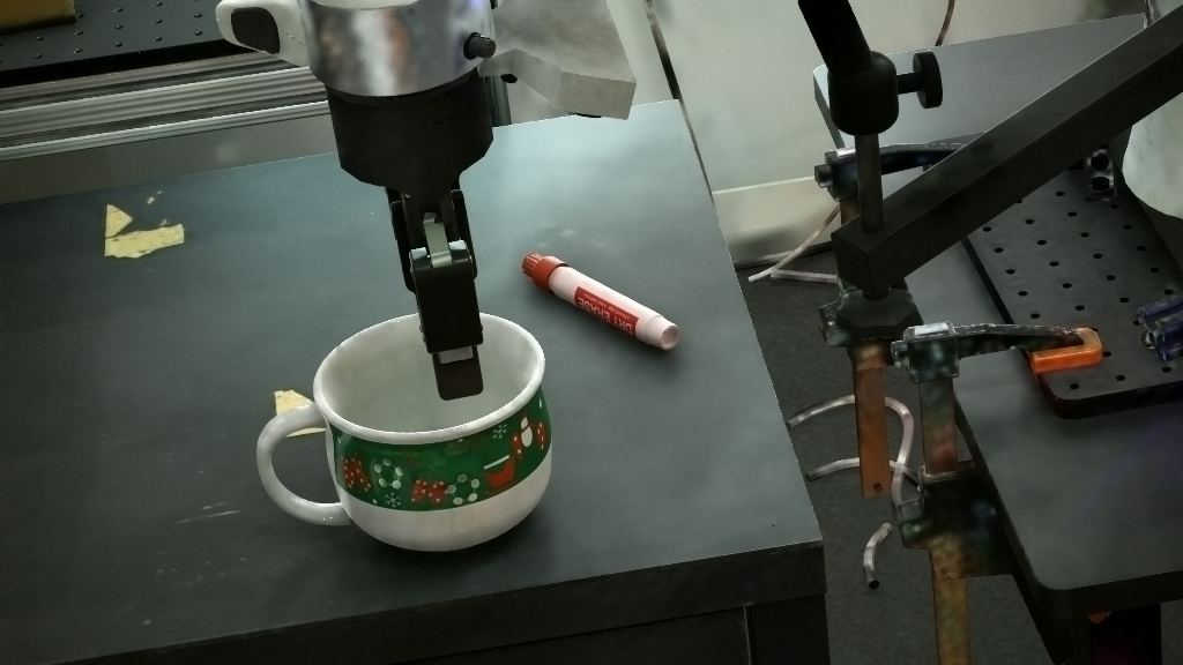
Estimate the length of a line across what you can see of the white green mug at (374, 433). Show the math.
Actual size ≈ 14.9 cm
Opposite edges: (260, 435), (550, 430)
Size in pixels = √((550 - 260)² + (435 - 430)²) = 290 px
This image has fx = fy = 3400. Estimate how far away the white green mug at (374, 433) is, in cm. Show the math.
Depth = focal length × actual size / size in pixels = 3400 × 14.9 / 290 = 174.7 cm
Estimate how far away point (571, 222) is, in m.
2.04
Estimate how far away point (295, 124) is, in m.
3.30
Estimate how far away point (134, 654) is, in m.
1.72
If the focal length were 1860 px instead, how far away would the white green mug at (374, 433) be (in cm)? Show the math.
Depth = focal length × actual size / size in pixels = 1860 × 14.9 / 290 = 95.6 cm
